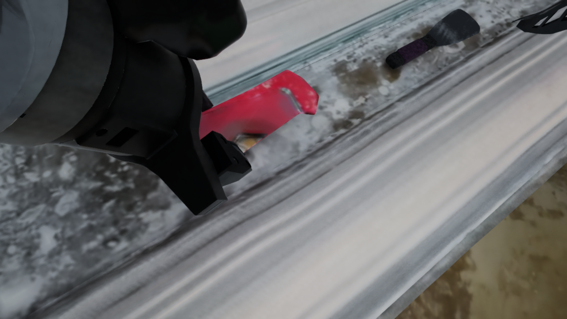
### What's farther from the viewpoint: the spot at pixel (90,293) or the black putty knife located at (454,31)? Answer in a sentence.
When the spot at pixel (90,293) and the black putty knife located at (454,31) are compared by camera distance, the farther is the black putty knife located at (454,31).

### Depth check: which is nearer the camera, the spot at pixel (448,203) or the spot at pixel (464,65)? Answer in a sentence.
Looking at the spot at pixel (448,203) and the spot at pixel (464,65), what sits nearer the lens is the spot at pixel (448,203).

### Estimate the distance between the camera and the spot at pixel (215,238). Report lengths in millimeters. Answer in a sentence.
The spot at pixel (215,238) has a depth from the camera of 294 mm.

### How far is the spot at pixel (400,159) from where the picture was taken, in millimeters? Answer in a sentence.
The camera depth at the spot at pixel (400,159) is 341 mm.

